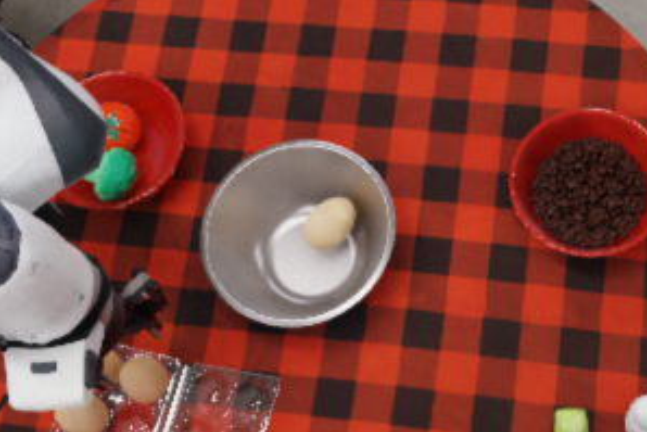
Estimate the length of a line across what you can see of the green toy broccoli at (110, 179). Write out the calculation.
True span ≈ 5.7 cm
Edge pixels: (97, 195), (131, 154)
Span in the image = √((131 - 97)² + (195 - 154)²) = 53 px
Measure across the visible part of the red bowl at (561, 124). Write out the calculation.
True span ≈ 15.3 cm
Edge pixels: (590, 109), (590, 256)
Span in the image = 256 - 109 = 147 px
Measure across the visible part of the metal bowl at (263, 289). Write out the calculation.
True span ≈ 20.0 cm
Edge pixels: (227, 303), (368, 163)
Span in the image = √((368 - 227)² + (303 - 163)²) = 199 px
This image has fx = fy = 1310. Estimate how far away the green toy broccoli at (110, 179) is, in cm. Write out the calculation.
Distance from the camera = focal length × true span / span in the image = 1310 × 5.7 / 53 = 140.9 cm
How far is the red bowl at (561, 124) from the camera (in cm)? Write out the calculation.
Distance from the camera = focal length × true span / span in the image = 1310 × 15.3 / 147 = 136.3 cm
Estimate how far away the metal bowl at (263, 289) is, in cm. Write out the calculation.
Distance from the camera = focal length × true span / span in the image = 1310 × 20.0 / 199 = 131.7 cm
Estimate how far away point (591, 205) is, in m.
1.361
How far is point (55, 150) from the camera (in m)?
1.009
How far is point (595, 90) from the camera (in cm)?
143.3
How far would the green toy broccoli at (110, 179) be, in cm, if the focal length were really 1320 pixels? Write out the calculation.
Distance from the camera = focal length × true span / span in the image = 1320 × 5.7 / 53 = 142.0 cm
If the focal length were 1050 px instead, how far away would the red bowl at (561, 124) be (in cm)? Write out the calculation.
Distance from the camera = focal length × true span / span in the image = 1050 × 15.3 / 147 = 109.3 cm
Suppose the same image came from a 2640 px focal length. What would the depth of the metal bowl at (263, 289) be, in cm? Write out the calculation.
Distance from the camera = focal length × true span / span in the image = 2640 × 20.0 / 199 = 265.3 cm
